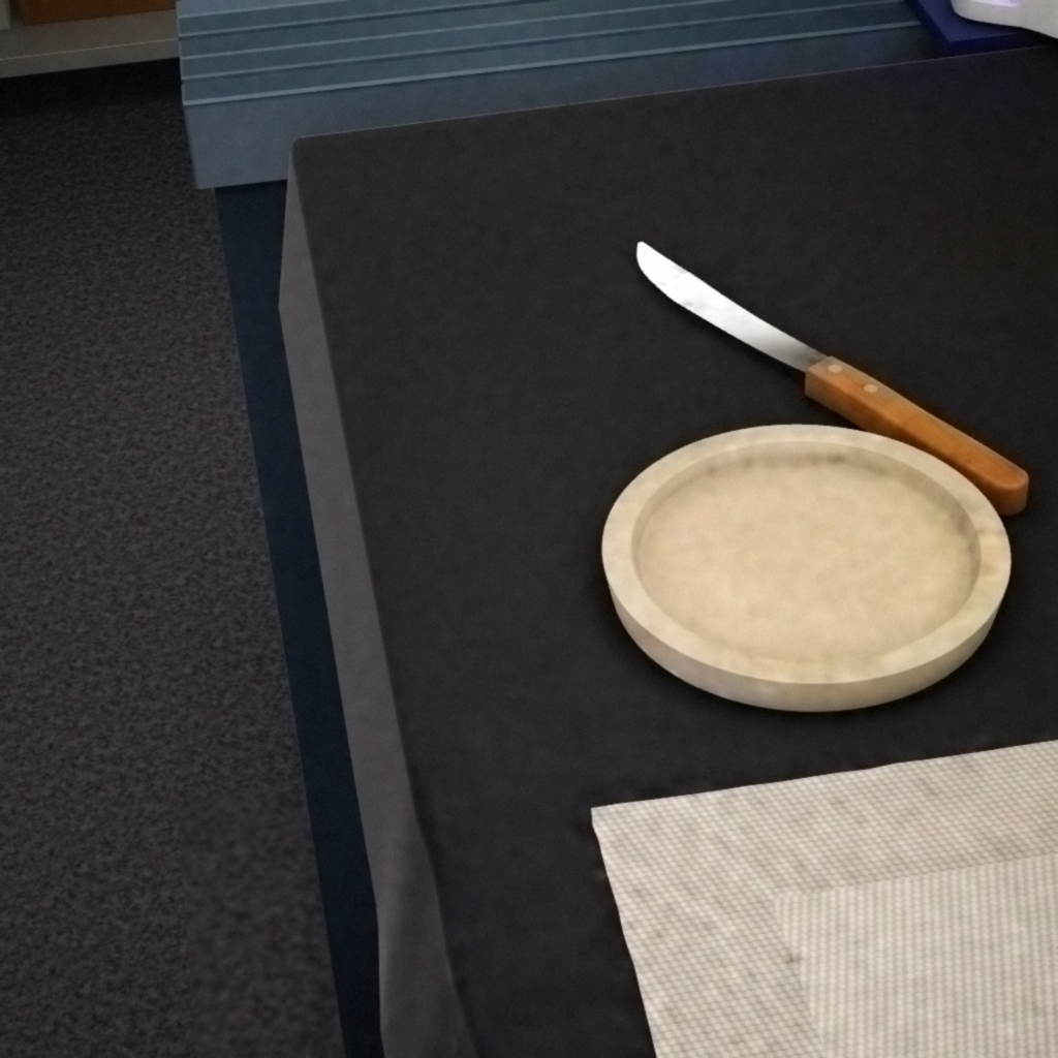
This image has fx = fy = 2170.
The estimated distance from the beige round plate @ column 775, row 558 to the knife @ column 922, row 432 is 7.9 centimeters.
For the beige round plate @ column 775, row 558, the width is 12.6 centimeters.
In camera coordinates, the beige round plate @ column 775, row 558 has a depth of 69.4 centimeters.
